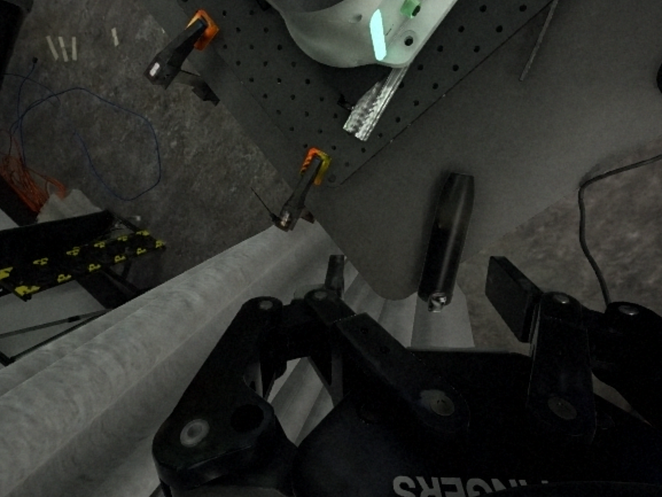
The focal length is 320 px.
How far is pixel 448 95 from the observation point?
0.340 m

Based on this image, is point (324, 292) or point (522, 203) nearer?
point (324, 292)

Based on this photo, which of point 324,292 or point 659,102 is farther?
point 659,102

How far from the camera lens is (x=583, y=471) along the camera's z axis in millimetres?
62

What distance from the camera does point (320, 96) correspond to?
36.5 cm

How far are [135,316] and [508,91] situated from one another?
0.459m

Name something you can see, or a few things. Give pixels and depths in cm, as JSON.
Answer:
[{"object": "black cylinder", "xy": [454, 204], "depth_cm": 33.5}]

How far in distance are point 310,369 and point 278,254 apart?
0.689ft

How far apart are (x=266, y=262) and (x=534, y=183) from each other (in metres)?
0.405

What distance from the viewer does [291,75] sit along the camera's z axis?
0.366m

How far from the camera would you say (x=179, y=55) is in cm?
38.0

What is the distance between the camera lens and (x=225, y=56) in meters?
0.383

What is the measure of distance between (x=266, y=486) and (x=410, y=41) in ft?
1.157

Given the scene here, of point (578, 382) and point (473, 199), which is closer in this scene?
point (578, 382)

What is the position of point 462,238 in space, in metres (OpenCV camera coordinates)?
(0.144, -0.013, 0.348)

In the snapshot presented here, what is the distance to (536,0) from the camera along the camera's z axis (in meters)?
0.282

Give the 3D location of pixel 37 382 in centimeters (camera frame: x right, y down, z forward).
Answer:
(-22.9, 10.3, 27.1)

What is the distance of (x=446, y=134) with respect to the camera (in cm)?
35.2
